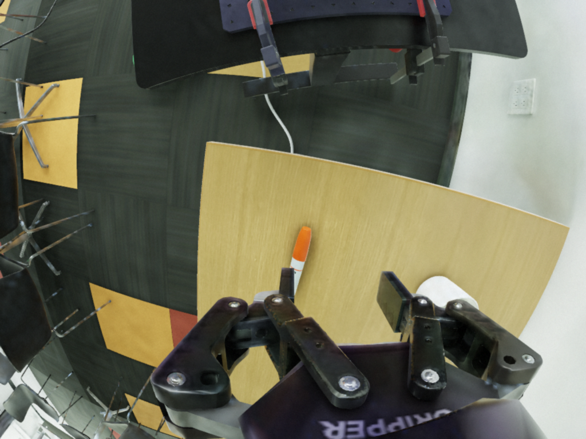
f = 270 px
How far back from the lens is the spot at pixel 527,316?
45.5 cm

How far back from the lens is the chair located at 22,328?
71.1 cm

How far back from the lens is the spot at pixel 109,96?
102.8 cm

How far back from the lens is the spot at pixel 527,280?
42.5 cm

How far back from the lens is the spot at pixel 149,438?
119.8 cm

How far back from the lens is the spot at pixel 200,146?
109.9 cm

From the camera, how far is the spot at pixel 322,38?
28.1 cm

